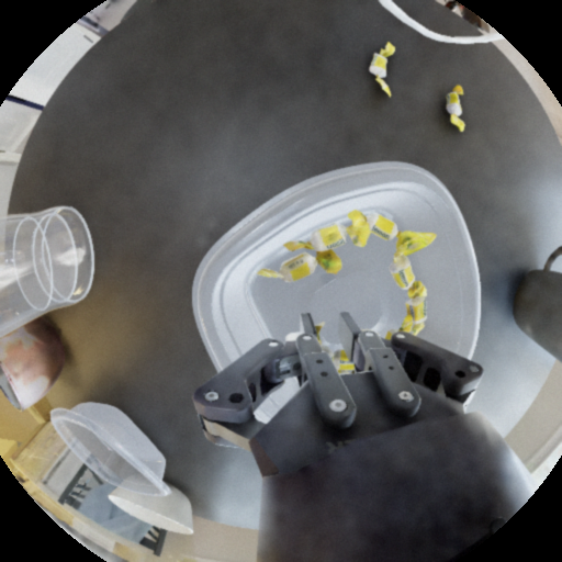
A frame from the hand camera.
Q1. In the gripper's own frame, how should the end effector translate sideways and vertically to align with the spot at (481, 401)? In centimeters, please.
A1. It's 26.2 cm right and 15.0 cm down in the gripper's frame.

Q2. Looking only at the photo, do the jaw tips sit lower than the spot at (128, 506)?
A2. No.

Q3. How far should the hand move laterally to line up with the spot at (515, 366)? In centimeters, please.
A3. Something like 32.4 cm right.

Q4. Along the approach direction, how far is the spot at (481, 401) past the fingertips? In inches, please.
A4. Close to 0.2 in.

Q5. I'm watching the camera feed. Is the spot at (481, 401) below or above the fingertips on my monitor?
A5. The spot at (481, 401) appears below the fingertips in the image.

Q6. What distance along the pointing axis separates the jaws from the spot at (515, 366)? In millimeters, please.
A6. Roughly 5 mm.

